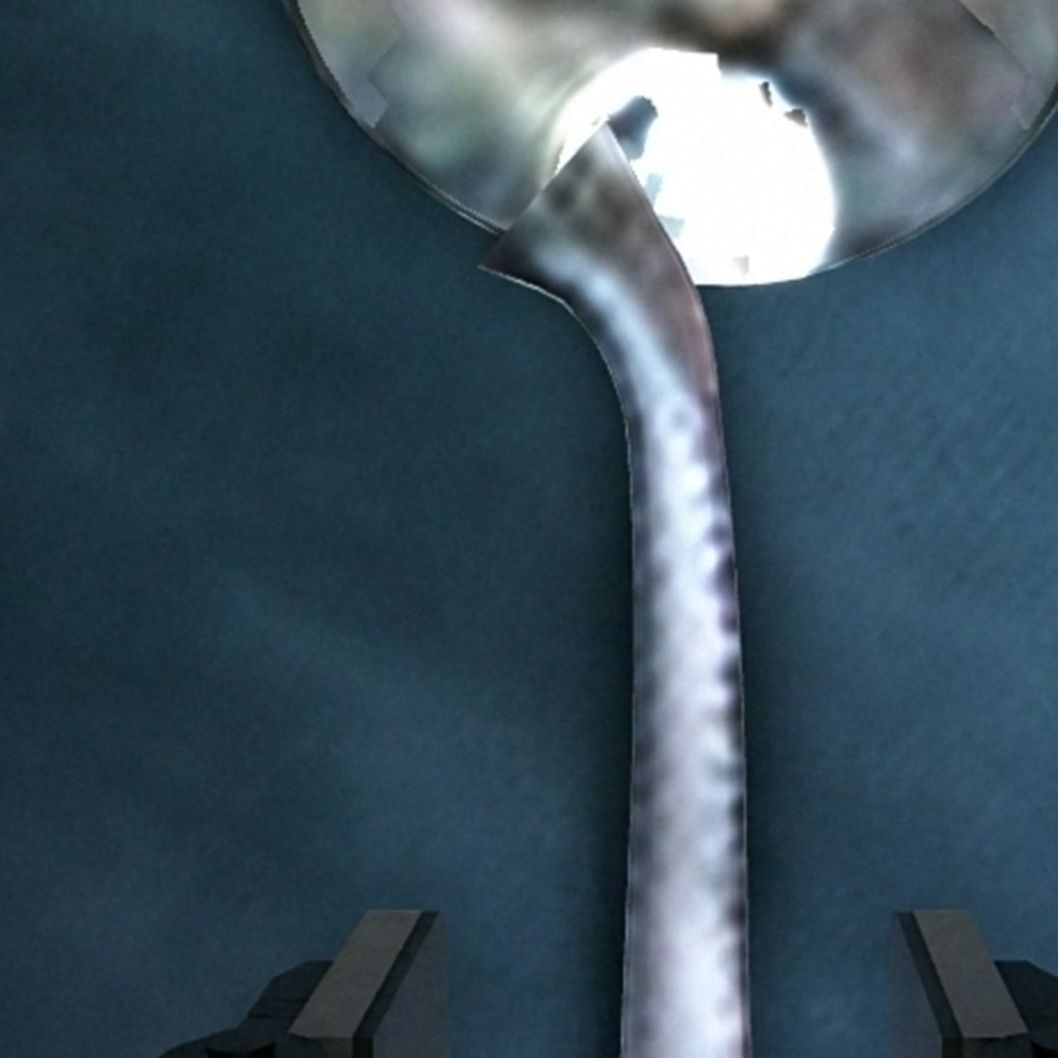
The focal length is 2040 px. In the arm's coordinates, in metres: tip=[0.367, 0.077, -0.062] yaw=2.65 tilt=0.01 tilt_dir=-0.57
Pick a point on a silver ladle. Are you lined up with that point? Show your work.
Silver ladle: pixel (774, 71)
Where the gripper would land: (674, 955)
Gap right in the image ≈ 0.010 m
Gap up in the image ≈ 0.089 m
Image right, in the arm's axes = (cos(yaw), sin(yaw)) = (cos(2.65), sin(2.65)) = (-0.882, 0.472)
Image up, in the arm's axes = (-sin(yaw), cos(yaw)) = (-0.472, -0.882)
Move = gap right × image right + gap up × image up = 0.010 × (-0.882, 0.472) + 0.089 × (-0.472, -0.882) = (-0.051, -0.074) m
New position = tip + move = (0.367, 0.077) + (-0.051, -0.074) = (0.316, 0.003) m
Length of the move = √((-0.051)² + (-0.074)²) = 0.090 m
Lined up (within 0.02 m)? 0.090 ≥ 0.02, so no
